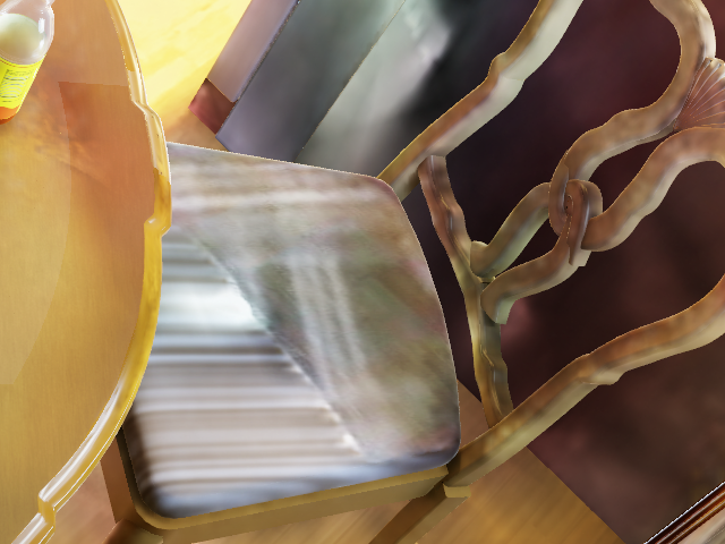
Of the wooden chair at x=315, y=385 and the bottle at x=8, y=73, the one sitting further away is the wooden chair.
The camera depth at pixel x=480, y=295 is 2.29 metres.
The z-distance from the camera to pixel x=269, y=360 is 2.18 metres.
From where the picture was taken, pixel x=482, y=445 is about 2.22 metres away.
From the lens, pixel x=181, y=197 is about 2.25 metres away.
The camera sees pixel x=357, y=452 at a depth of 2.17 metres.
